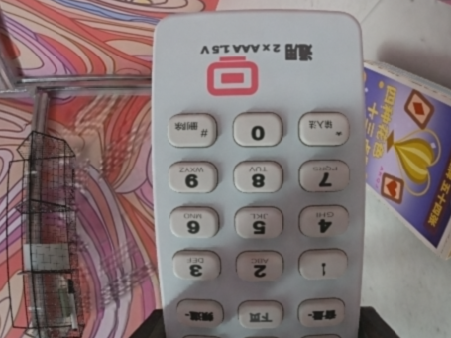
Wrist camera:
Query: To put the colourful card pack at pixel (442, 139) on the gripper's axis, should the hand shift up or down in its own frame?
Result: Go up.
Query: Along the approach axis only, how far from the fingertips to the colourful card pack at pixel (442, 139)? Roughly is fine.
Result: About 5 centimeters, forward only.
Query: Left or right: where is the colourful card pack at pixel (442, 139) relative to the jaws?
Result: Right!
